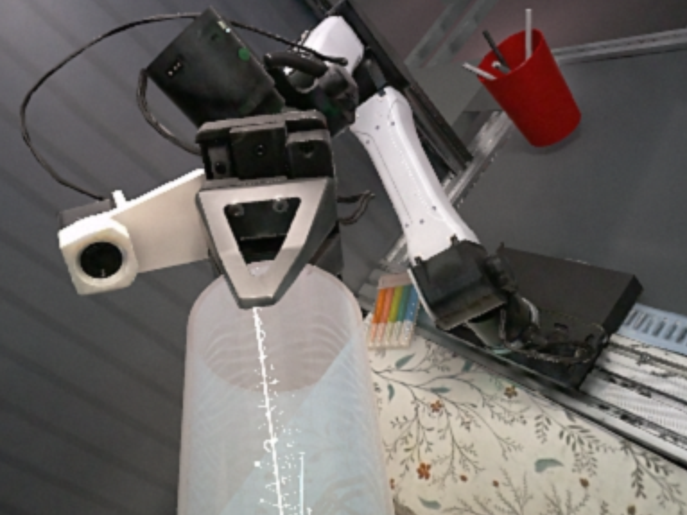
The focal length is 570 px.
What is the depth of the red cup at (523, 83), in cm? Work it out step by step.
Physical size ~ 16.3 cm
Endpoints: (502, 41), (553, 143)
Size in the image = sqrt((553 - 502)**2 + (143 - 41)**2) = 114 px
Depth = focal length * physical size / size in the image = 570 * 16.3 / 114 = 81.5 cm
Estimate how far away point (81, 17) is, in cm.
65.1
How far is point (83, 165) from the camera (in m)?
0.683
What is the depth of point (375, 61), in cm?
62.0
